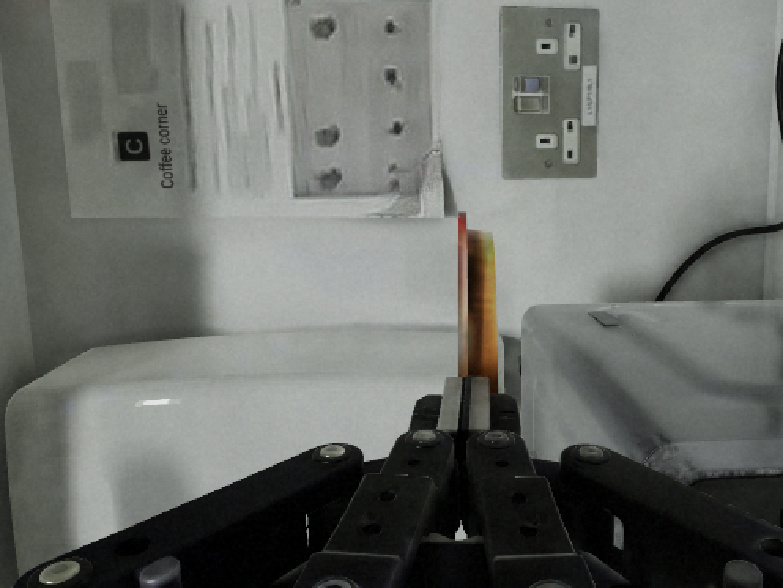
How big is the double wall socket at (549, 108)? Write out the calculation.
Physical size ≈ 14.4 cm
Endpoints: (549, 7), (549, 177)
Size in the image = 177 - 7 = 170 px
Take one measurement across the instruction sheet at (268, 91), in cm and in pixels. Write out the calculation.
Physical size ≈ 31.5 cm
Endpoints: (58, 91), (440, 91)
Size in the image = 440 - 58 = 382 px
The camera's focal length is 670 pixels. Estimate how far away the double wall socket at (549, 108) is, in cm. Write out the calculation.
Distance from the camera = focal length × physical size / size in the image = 670 × 14.4 / 170 = 56.8 cm
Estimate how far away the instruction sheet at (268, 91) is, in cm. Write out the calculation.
Distance from the camera = focal length × physical size / size in the image = 670 × 31.5 / 382 = 55.2 cm
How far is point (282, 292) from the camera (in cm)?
59.0
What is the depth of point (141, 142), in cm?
56.2
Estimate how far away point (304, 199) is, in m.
0.58
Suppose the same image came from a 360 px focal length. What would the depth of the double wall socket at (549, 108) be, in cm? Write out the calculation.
Distance from the camera = focal length × physical size / size in the image = 360 × 14.4 / 170 = 30.5 cm
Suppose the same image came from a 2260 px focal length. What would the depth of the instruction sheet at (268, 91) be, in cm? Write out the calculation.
Distance from the camera = focal length × physical size / size in the image = 2260 × 31.5 / 382 = 186.4 cm
